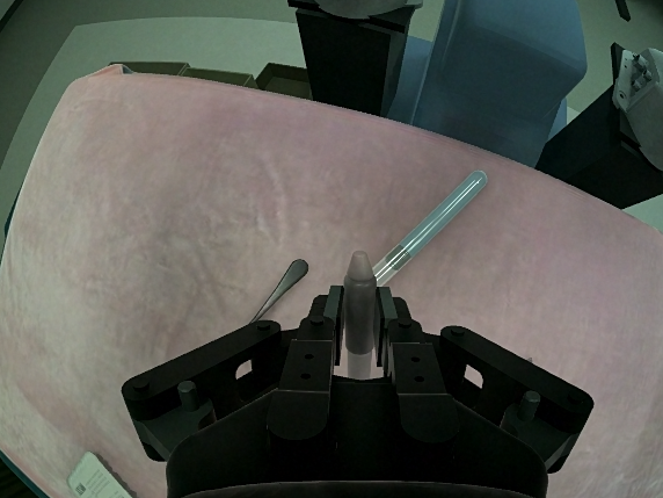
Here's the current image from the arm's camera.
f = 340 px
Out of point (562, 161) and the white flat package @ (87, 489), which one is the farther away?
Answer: point (562, 161)
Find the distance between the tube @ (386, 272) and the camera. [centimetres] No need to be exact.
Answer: 31
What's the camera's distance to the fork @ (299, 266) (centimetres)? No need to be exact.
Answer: 34
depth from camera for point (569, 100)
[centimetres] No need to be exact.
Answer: 108
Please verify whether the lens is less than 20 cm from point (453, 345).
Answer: yes
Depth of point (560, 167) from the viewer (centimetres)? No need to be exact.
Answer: 53
